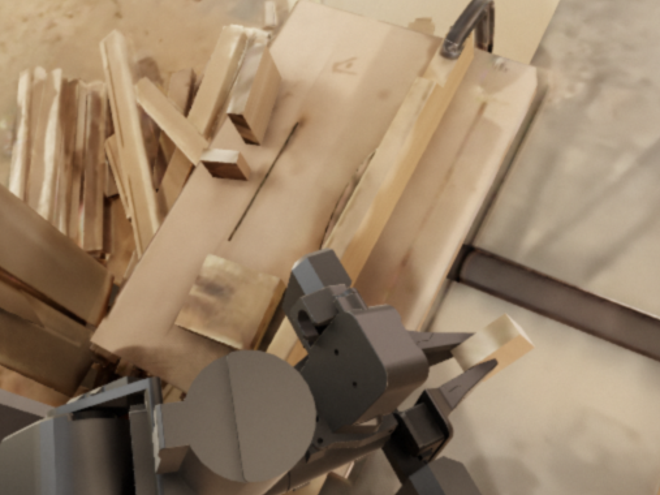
Pick the farther one: the wooden fence strip @ (413, 125) or the wooden block @ (497, 341). Answer in a sentence.
Answer:
It's the wooden fence strip.
Let me know the depth of the brown leaning board @ (37, 258). Tell me briefly.
Answer:
About 5.1 ft from the camera.
Report the depth value at pixel (27, 115). Tell me briefly.
Answer:
Maybe 6.7 ft.
If you stretched a string from the brown leaning board @ (37, 258) straight to the wooden block @ (497, 341), how long would it be? Answer in a sentence.
Answer:
It comes to 4.3 ft.
What's the z-distance of pixel (206, 390) from the camera? Tell me briefly.
Answer:
About 1.1 ft from the camera.
Is pixel (401, 41) nearer to the camera than pixel (102, 215), or the other way round? Answer in a sentence.
Answer:
That's pixel (401, 41).
Find the distance between pixel (427, 190) and the camera. Tell me briefly.
Answer:
3.2 ft from the camera.
